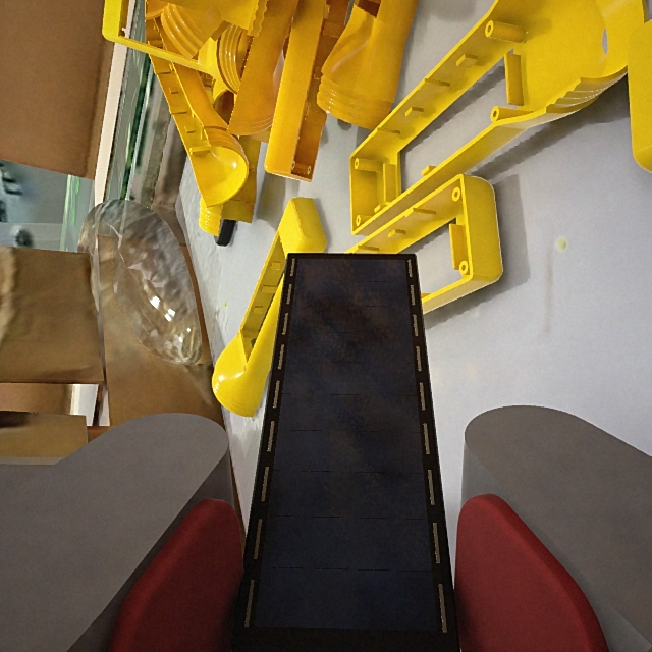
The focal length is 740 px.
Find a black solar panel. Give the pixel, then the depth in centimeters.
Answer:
[343, 361], 14.0 centimeters

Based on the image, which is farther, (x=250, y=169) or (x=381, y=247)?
(x=250, y=169)

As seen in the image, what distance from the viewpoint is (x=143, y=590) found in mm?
79

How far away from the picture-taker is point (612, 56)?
0.715ft

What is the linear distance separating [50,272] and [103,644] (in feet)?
2.249

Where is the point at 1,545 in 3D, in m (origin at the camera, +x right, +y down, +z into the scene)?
(-0.037, 0.025, 0.084)

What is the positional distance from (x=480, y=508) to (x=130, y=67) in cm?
79.1

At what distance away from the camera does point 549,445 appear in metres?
0.100

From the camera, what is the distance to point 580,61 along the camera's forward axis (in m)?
0.230

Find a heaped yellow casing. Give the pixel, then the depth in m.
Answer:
(196, 111), 0.449 m

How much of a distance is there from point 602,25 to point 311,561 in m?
0.193

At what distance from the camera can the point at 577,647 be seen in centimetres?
7.5

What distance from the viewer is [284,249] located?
0.431 m

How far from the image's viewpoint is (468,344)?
28.2 centimetres

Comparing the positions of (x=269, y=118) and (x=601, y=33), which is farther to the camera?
(x=269, y=118)

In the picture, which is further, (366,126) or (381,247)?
(366,126)

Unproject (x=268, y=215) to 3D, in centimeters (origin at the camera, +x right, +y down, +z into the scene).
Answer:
(-4.0, -7.6, 51.2)

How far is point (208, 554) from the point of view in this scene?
0.092 meters

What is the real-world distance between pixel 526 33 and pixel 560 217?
0.063 metres
